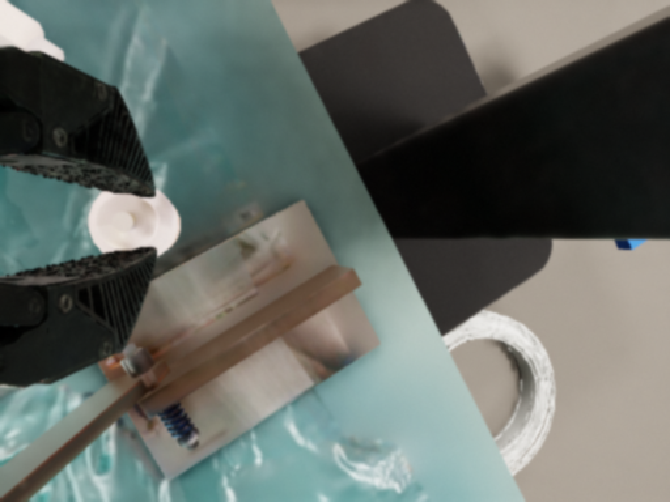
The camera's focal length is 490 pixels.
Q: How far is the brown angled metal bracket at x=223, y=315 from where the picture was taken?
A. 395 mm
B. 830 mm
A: A
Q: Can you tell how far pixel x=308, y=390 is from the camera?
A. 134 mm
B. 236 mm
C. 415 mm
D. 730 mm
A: C
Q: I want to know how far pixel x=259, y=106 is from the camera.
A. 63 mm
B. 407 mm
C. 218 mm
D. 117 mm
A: B
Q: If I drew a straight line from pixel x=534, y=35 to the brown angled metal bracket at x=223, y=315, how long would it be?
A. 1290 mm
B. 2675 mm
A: A
